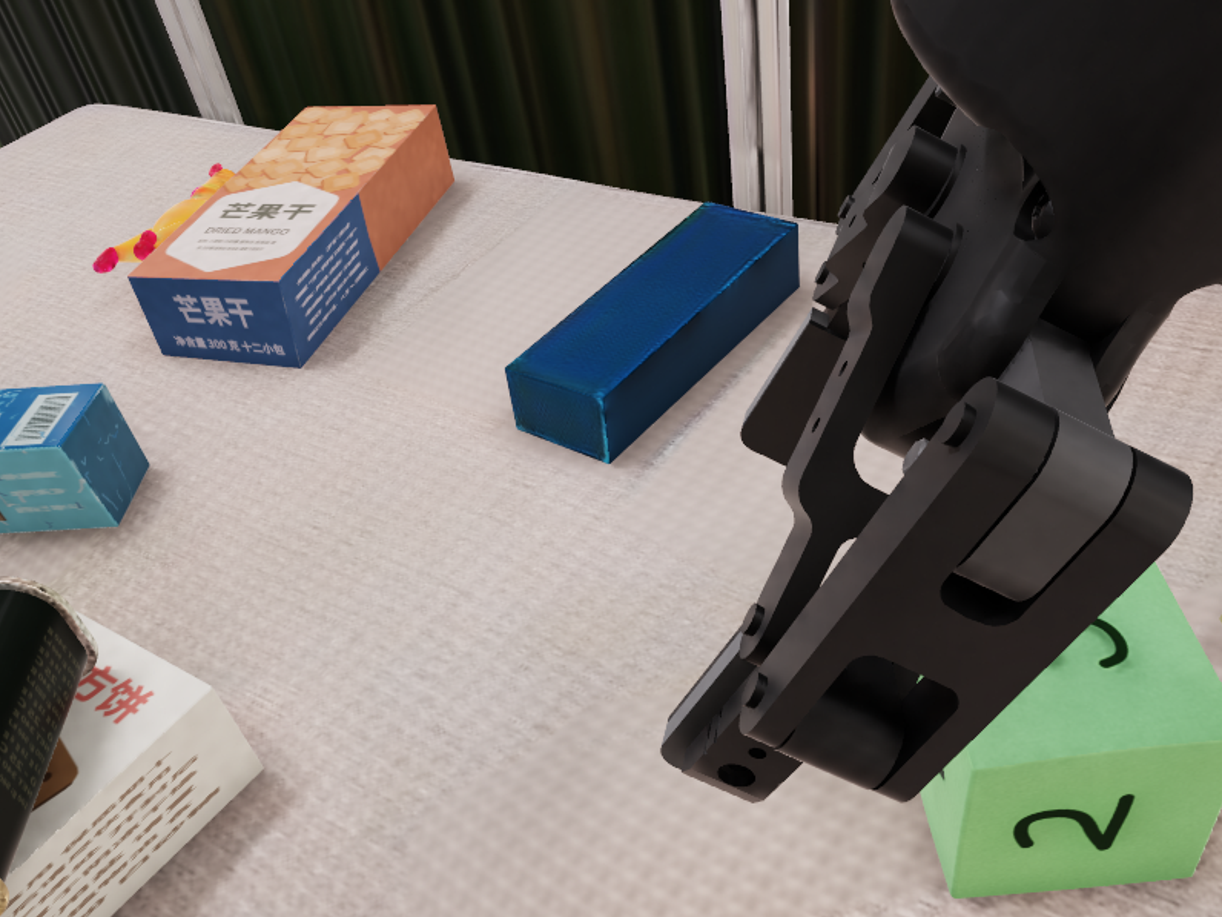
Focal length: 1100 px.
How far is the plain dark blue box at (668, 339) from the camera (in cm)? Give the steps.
True size ≈ 6.5 cm
Edges: (615, 276), (701, 378)
Size in pixels = √((701 - 615)² + (378 - 276)²) = 133 px
Depth = focal length × true size / size in pixels = 1100 × 6.5 / 133 = 53.8 cm
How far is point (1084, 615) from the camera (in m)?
0.124
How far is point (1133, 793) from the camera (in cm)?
28.5
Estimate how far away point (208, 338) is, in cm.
58.1
